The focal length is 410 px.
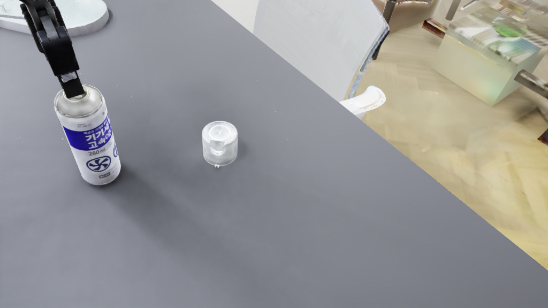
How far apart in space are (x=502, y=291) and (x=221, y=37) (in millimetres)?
742

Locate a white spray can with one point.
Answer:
(92,162)

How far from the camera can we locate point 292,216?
632 mm

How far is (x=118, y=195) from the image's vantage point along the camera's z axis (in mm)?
631

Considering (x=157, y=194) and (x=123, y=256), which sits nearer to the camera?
(x=123, y=256)

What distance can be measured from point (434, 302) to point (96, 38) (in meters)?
0.841

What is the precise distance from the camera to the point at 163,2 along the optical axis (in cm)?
102.4

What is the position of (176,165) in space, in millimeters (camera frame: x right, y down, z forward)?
(-163, 19, 681)

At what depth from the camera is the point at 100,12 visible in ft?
3.055

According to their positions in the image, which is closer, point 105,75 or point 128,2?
point 105,75

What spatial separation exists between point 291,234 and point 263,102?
29.9cm

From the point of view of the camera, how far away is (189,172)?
67.2 cm

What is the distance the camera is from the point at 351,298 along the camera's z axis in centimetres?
55.3

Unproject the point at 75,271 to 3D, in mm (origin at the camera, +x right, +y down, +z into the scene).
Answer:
(-267, 158, 545)

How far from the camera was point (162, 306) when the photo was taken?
0.524m

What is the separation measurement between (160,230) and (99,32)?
0.549 meters

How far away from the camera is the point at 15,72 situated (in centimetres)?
80.1

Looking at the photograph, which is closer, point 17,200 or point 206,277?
point 206,277
